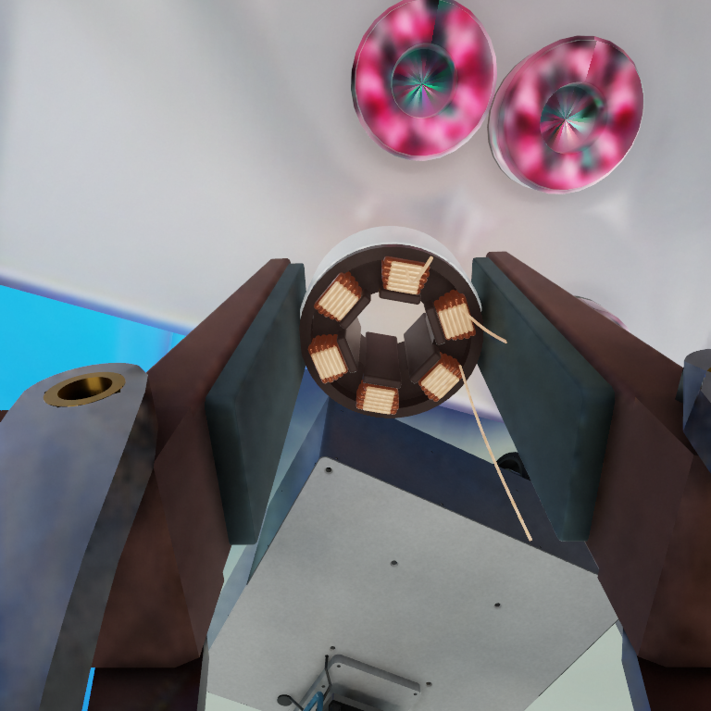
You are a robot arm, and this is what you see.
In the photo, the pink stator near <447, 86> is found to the right of the gripper.
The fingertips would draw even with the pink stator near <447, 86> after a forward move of 0.040 m.
